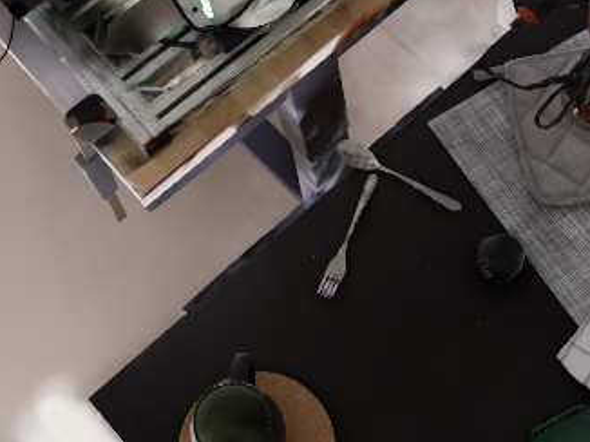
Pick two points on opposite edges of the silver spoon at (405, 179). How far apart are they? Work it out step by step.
Actual span: about 17.4 cm
Edges: (336, 145), (461, 207)
Span in pixels = sqrt((461 - 336)^2 + (207 - 145)^2) = 140 px
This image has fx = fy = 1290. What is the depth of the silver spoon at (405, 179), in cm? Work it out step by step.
Distance from the camera = focal length * actual span / span in pixels = 1290 * 17.4 / 140 = 160.3 cm
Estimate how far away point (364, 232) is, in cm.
159.5
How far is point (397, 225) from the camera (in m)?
1.594
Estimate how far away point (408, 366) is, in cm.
151.5
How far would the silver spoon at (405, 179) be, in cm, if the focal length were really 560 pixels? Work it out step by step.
Distance from the camera = focal length * actual span / span in pixels = 560 * 17.4 / 140 = 69.6 cm
